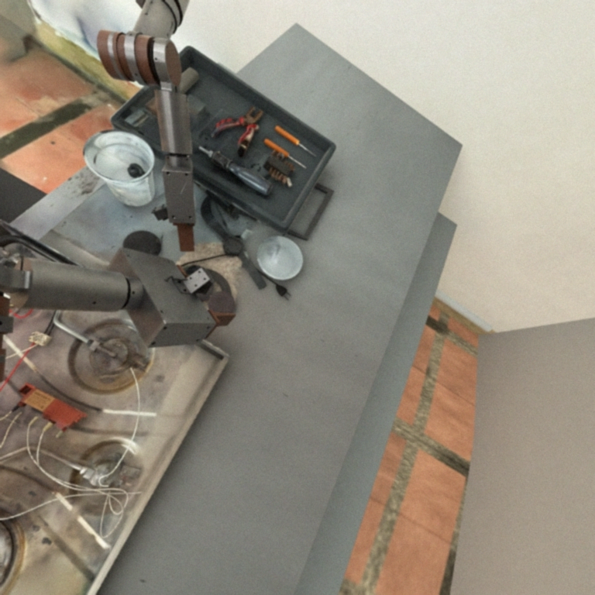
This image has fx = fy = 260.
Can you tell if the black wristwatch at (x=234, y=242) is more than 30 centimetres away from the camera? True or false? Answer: True
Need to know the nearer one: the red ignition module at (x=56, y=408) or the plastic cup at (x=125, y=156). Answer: The red ignition module
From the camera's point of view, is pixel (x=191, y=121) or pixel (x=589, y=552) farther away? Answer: Pixel (x=589, y=552)
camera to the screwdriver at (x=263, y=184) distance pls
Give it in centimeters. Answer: 60.3 centimetres
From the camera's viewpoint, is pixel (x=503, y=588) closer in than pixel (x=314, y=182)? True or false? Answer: False
